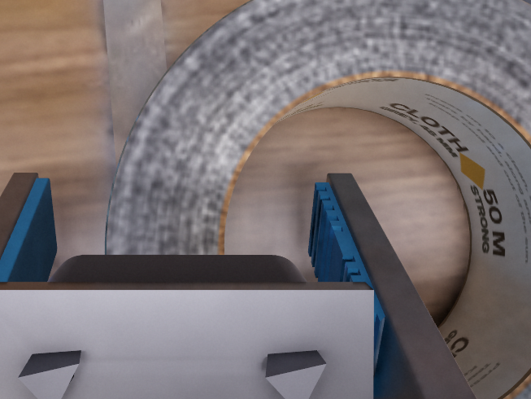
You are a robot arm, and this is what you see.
### What's the sideways correction so the jaws line up with the spot at pixel (524, 60)? In millimeters, please.
right: 79

### How far does the spot at pixel (155, 79) sit from the gripper fingertips? In millimeters, please. Number only.
54

### How far forward of the tool tip is the spot at pixel (524, 60), along the tool axis? In millimeters, please. Number only.
7

